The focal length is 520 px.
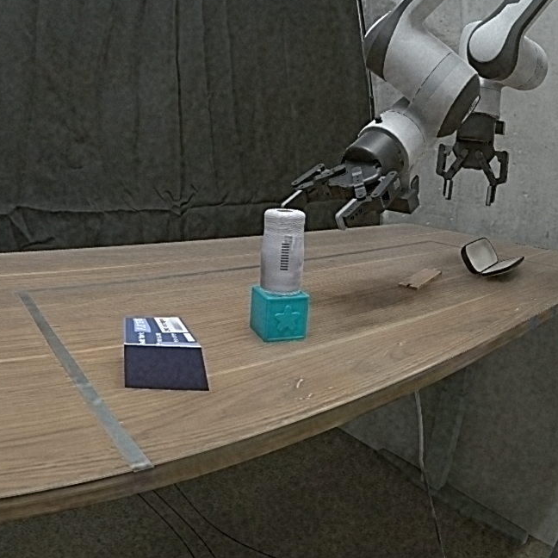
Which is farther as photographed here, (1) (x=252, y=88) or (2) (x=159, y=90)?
(1) (x=252, y=88)

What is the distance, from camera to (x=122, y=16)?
109.6 centimetres

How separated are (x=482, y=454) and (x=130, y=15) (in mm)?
1636

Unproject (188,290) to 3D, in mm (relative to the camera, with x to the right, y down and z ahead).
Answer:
(-139, 19, 789)

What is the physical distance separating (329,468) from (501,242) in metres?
0.973

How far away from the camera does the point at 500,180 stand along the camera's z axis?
0.881m

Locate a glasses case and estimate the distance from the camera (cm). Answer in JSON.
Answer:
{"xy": [474, 251], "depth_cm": 105.8}

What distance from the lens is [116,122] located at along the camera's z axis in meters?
1.148

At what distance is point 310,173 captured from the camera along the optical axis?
70.0 centimetres

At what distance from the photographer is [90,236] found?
1.112m

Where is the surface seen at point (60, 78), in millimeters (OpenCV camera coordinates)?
(-483, -441, 1013)

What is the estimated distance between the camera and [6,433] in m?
0.354

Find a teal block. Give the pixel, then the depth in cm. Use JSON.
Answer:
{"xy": [293, 318], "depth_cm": 60.8}

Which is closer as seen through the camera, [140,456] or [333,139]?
[140,456]

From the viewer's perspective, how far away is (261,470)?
1.746 meters

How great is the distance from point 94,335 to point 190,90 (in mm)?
859

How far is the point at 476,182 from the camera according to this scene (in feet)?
4.808

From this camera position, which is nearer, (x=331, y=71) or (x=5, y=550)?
(x=5, y=550)

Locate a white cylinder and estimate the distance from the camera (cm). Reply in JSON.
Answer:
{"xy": [275, 266], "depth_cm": 59.3}

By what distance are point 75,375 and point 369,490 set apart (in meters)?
1.440
